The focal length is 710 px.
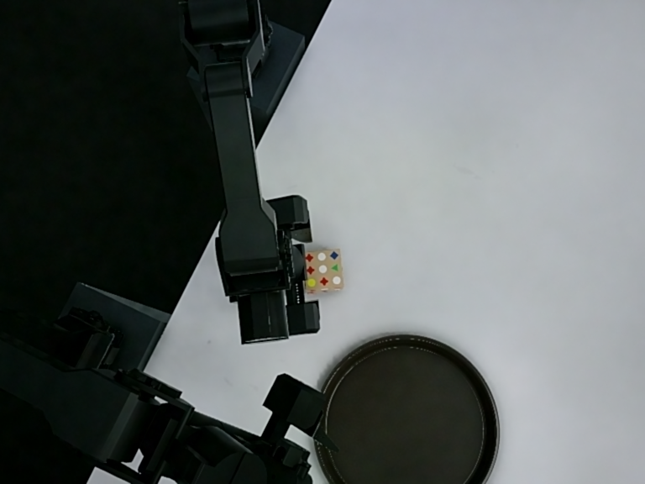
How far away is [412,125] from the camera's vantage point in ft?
3.702

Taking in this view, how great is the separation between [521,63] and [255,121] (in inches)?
17.46

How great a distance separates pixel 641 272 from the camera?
1088mm

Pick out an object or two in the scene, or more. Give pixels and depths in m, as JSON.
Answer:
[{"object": "tan puzzle cube", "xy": [325, 262], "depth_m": 1.034}]

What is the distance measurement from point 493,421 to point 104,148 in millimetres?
1308

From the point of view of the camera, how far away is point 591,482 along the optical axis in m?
1.034

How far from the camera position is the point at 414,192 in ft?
3.639

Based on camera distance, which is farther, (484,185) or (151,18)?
(151,18)

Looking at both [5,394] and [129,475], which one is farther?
[5,394]

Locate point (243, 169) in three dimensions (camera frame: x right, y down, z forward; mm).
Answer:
(-83, -76, 738)

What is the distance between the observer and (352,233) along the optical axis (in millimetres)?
1098

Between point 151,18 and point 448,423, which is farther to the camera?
point 151,18

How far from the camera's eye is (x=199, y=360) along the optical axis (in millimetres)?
1064

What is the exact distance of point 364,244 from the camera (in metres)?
1.095

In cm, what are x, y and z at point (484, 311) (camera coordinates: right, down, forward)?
(24.6, 10.5, 107.7)

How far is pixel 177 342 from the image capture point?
1069 millimetres

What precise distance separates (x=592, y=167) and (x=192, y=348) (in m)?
0.682

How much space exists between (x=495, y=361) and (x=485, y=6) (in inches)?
22.66
